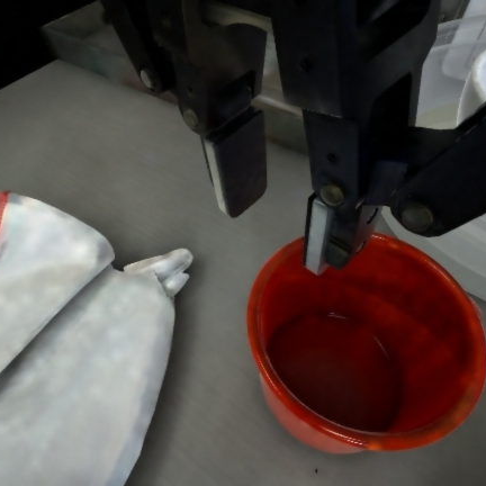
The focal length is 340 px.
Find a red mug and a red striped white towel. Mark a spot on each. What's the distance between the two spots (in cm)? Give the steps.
Red mug: pixel (417, 371), depth ≈ 17.2 cm
Red striped white towel: pixel (60, 366), depth ≈ 19.1 cm
Offset in the image plane ≈ 18.9 cm
Depth offset = 19.1 - 17.2 = 1.9 cm
Straight-line distance = √(offset in the image plane² + depth offset²) = √(18.9² + 1.9²) = 19.0 cm
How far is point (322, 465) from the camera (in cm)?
17.5
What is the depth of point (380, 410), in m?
0.187
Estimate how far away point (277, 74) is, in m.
0.391
